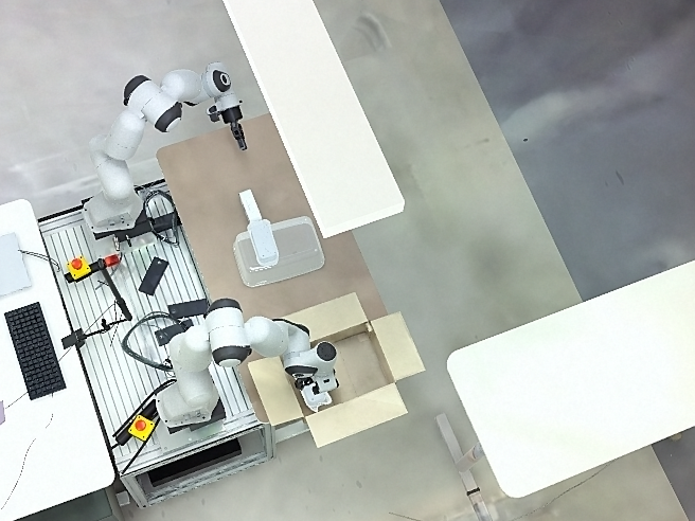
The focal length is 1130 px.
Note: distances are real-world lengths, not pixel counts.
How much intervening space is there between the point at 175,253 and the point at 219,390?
1.933 ft

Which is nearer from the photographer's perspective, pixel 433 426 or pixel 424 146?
pixel 433 426

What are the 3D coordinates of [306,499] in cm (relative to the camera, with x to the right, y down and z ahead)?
(-17.5, 102.8, 485.7)

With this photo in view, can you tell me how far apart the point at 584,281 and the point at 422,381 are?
93.0 cm

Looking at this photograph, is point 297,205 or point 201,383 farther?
point 297,205

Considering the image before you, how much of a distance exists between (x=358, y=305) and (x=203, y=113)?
1.847m

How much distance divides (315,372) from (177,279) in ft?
2.902

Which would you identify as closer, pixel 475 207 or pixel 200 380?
pixel 200 380

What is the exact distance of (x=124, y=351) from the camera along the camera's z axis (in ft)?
14.095

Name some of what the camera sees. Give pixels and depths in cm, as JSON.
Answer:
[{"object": "translucent white plastic bin", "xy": [302, 235], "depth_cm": 424.2}, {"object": "keyboard", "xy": [34, 349], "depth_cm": 419.4}]

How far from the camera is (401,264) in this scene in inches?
208.80

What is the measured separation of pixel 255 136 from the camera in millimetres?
4513

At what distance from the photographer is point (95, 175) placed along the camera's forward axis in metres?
5.412

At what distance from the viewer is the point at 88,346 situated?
4301 millimetres

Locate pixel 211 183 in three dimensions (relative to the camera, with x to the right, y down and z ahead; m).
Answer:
(-0.532, -0.300, 4.422)

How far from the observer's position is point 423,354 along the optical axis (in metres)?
5.135

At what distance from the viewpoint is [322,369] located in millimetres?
3807

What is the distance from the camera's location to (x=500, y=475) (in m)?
4.034
